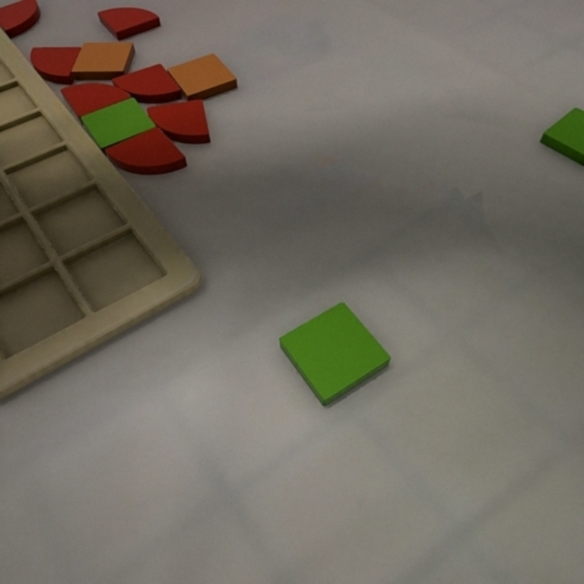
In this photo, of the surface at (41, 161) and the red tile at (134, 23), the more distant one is the red tile at (134, 23).
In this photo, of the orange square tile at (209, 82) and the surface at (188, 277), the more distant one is the orange square tile at (209, 82).
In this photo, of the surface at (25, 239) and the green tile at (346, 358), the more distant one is the surface at (25, 239).
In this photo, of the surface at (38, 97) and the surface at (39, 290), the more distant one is the surface at (38, 97).
